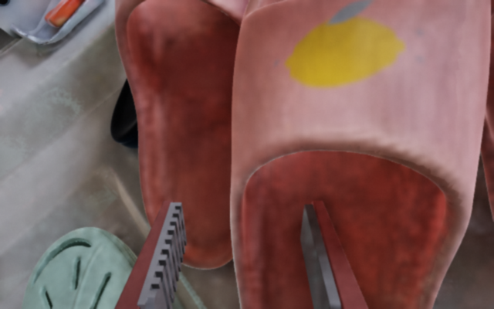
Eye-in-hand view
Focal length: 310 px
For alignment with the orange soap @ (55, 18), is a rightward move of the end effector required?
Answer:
no
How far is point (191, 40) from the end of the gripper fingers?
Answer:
~6.3 inches
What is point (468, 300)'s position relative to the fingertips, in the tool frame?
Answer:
4.8 inches right, 2.9 inches down, 0.7 inches forward
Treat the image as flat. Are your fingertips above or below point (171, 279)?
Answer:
above
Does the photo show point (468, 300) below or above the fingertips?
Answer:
below
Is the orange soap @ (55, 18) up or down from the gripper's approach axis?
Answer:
up
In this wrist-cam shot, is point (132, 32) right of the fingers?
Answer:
no
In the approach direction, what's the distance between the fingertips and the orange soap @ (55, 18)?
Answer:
~10.7 inches
